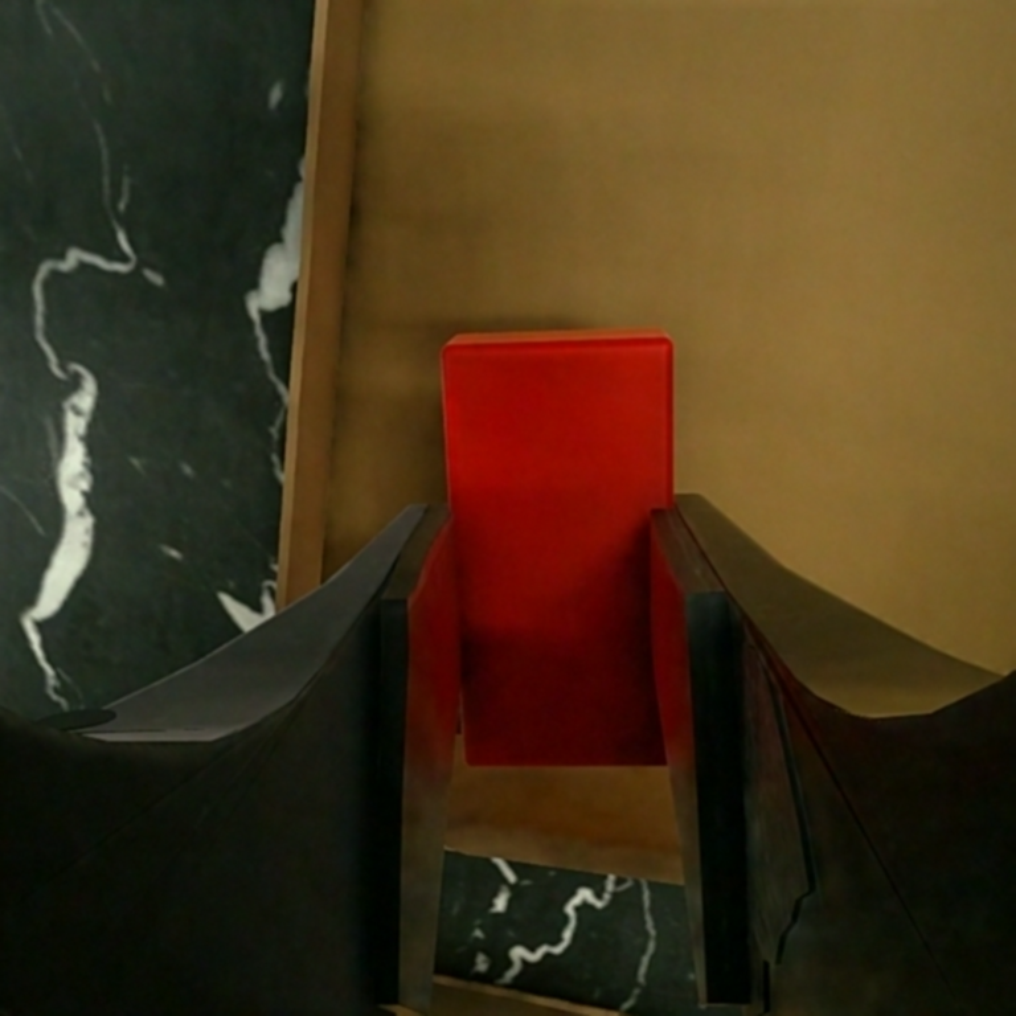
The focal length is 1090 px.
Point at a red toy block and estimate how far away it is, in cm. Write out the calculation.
Location: (574, 421)
Opposite edges: (556, 330), (561, 767)
Size in the image = √((561 − 556)² + (767 − 330)²) = 437 px
True size ≈ 5.9 cm
Distance from the camera = focal length × true size / size in the image = 1090 × 5.9 / 437 = 14.7 cm
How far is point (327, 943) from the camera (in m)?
0.093
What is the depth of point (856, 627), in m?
0.093
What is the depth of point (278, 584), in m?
0.165
